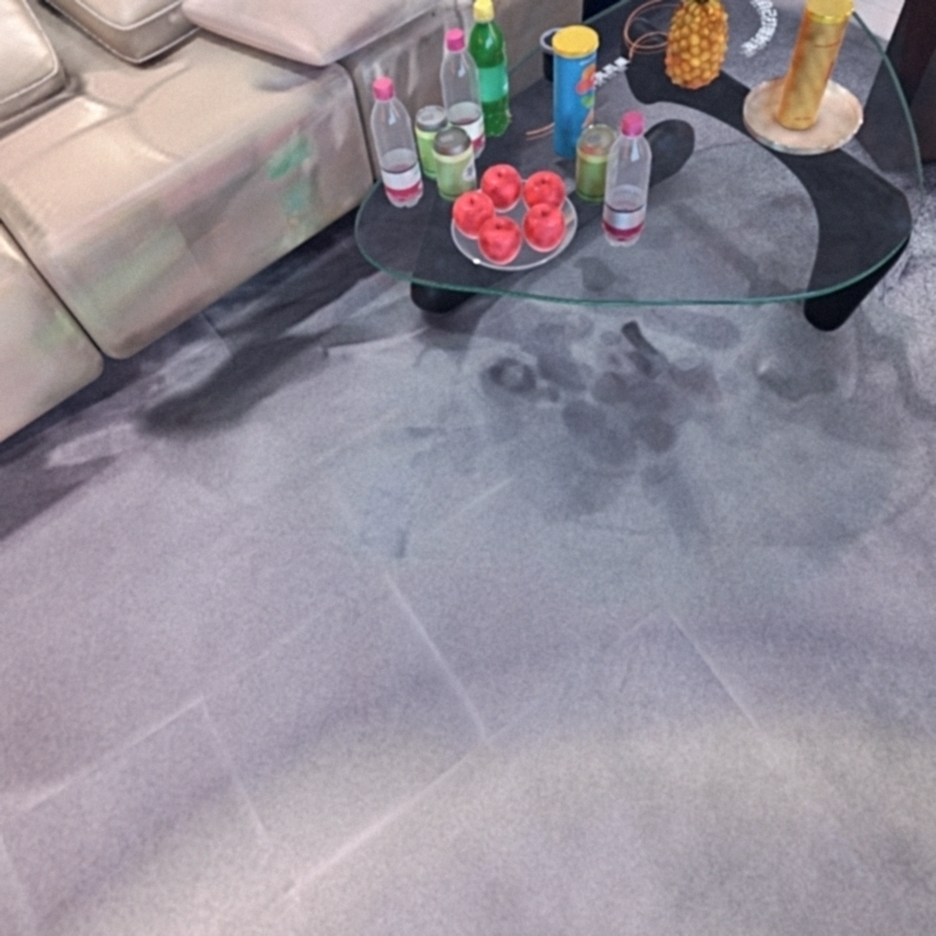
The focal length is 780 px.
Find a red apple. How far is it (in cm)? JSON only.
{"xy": [492, 239], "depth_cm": 121.6}
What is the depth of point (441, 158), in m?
1.279
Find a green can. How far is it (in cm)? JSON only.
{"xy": [453, 165], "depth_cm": 128.5}
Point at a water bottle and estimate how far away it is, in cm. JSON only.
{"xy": [395, 117], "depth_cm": 121.6}
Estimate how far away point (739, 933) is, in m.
1.113
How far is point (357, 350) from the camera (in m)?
1.704
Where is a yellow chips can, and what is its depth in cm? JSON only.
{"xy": [824, 37], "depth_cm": 121.8}
